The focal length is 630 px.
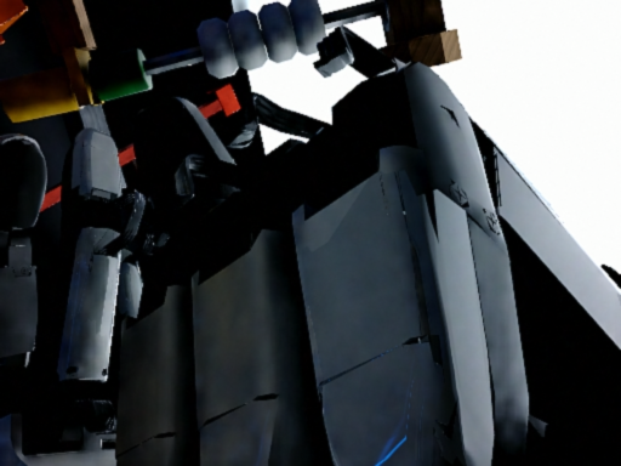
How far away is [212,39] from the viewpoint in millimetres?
283

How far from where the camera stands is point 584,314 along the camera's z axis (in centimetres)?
7.6

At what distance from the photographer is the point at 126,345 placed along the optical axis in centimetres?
8.8

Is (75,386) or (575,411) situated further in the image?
(75,386)

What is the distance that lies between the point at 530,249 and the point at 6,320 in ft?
0.837

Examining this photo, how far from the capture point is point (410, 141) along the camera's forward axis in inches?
2.46

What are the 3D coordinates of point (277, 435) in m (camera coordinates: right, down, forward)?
(-0.003, 0.019, 0.060)

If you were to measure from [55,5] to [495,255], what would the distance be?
27.6 centimetres

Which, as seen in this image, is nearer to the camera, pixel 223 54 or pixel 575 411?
pixel 575 411

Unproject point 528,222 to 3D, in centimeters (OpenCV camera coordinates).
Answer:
(2.6, -0.1, 7.6)

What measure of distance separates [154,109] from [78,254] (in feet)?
0.282

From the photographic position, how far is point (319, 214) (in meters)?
0.063

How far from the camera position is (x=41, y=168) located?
10.55 inches

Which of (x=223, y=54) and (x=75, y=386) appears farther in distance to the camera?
(x=223, y=54)

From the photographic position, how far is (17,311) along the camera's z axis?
276 mm

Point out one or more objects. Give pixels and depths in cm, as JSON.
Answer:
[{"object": "green-handled rod", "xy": [124, 78], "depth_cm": 28.8}]

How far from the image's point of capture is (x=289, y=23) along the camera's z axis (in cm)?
28.5

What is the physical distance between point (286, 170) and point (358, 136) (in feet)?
0.039
